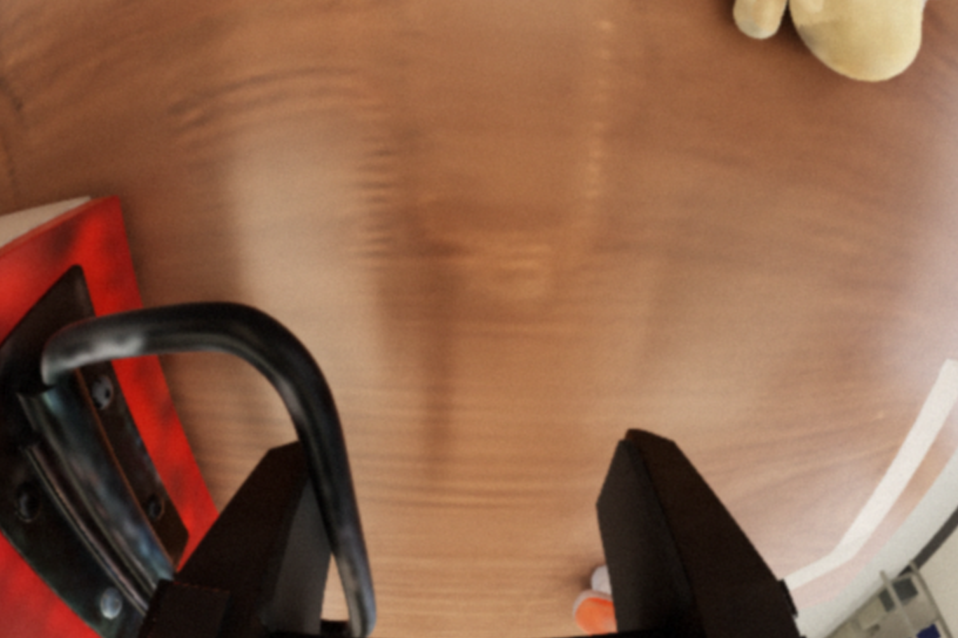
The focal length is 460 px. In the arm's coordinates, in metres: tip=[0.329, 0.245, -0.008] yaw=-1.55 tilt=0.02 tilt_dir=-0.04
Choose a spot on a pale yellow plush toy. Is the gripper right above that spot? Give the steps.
Pale yellow plush toy: pixel (828, 32)
Where the gripper would land: (468, 378)
Gap right in the image ≈ 0.064 m
Gap up in the image ≈ 0.090 m
Image right, in the arm's axes = (cos(yaw), sin(yaw)) = (cos(-1.55), sin(-1.55)) = (0.021, -1.000)
Image up, in the arm's axes = (-sin(yaw), cos(yaw)) = (1.000, 0.021)
Move = gap right × image right + gap up × image up = 0.064 × (0.021, -1.000) + 0.090 × (1.000, 0.021) = (0.091, -0.062) m
Target = tip + move = (0.329, 0.245) + (0.091, -0.062) = (0.420, 0.183) m
Length of the move = √(0.091² + (-0.062)²) = 0.110 m
Lined up (within 0.02 m)? 0.110 ≥ 0.02, so no
